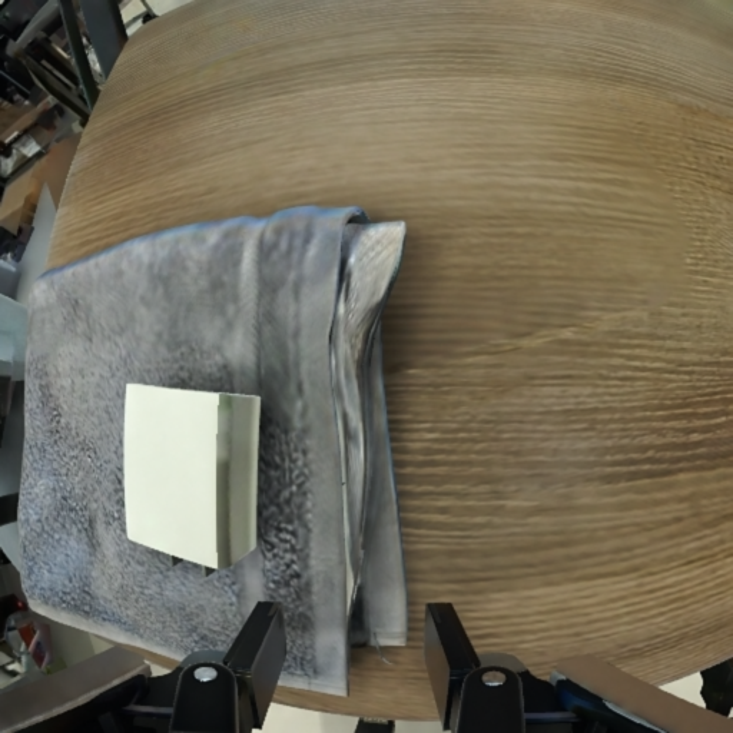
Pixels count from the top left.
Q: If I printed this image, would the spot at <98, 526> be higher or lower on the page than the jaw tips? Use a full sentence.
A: The spot at <98, 526> is higher in the image.
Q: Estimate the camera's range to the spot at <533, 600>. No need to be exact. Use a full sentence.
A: From the lens, the spot at <533, 600> is about 11 cm away.
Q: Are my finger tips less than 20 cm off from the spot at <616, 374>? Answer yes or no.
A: Yes.
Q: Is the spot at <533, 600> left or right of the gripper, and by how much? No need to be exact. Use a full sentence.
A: I need to move sideways to line up with the spot at <533, 600>, and the move is 6 cm right.
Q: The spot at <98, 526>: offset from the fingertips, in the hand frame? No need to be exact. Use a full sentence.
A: The move that takes the tool tip to the spot at <98, 526>, in its own frame, is 11 cm left, 2 cm up and 2 cm forward.
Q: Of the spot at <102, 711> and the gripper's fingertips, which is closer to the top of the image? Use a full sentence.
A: The gripper's fingertips are closer to the top edge than the spot at <102, 711>.
